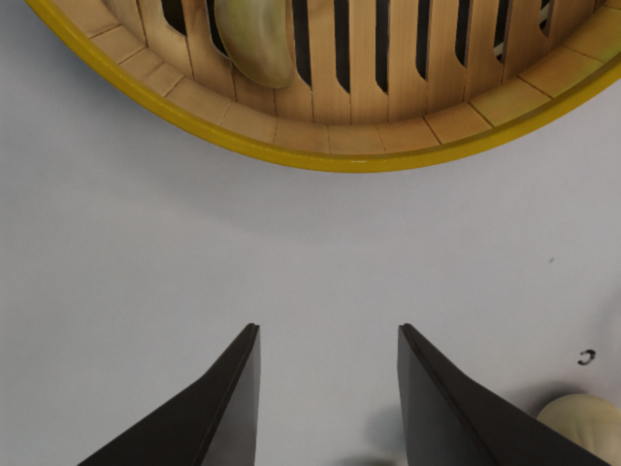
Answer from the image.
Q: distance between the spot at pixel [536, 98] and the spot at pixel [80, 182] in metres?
0.190m
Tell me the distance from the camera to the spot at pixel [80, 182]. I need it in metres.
0.231m
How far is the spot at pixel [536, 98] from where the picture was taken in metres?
0.162m
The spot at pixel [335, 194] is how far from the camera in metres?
0.235m
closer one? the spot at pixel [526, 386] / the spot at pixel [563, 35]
the spot at pixel [563, 35]
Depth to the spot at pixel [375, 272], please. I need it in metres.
0.256m
